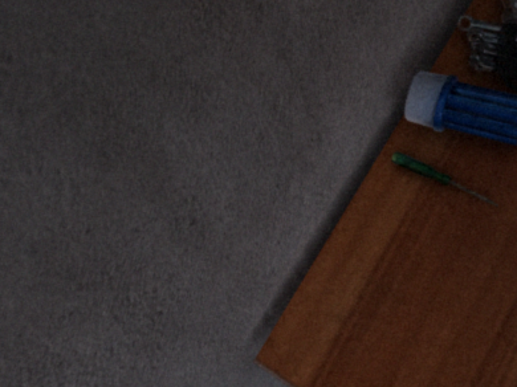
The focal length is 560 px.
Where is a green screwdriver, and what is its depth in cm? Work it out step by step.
Position in the image: (411, 166)
Edges: (392, 155), (498, 204)
Apparent size = sqrt((498 - 392)^2 + (204 - 155)^2) = 117 px
True size ≈ 11.9 cm
Distance = focal length * true size / apparent size = 560 * 11.9 / 117 = 57.0 cm
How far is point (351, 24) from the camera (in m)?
0.510
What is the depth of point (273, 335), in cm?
57.9
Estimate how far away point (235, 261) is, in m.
0.508
